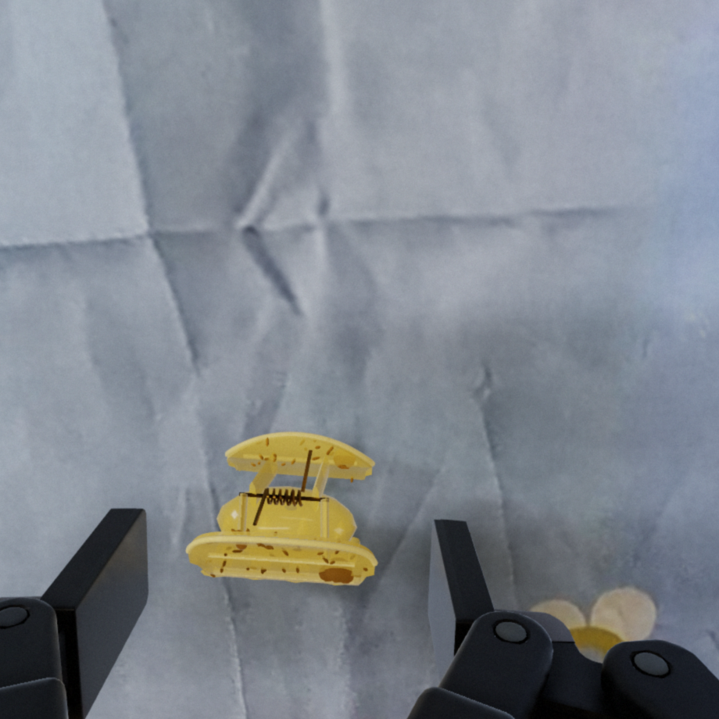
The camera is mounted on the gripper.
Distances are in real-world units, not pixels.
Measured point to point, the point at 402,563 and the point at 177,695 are 7.1 centimetres apart.
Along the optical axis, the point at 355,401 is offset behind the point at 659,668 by 7.4 centimetres.
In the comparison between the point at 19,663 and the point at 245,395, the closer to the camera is the point at 19,663.
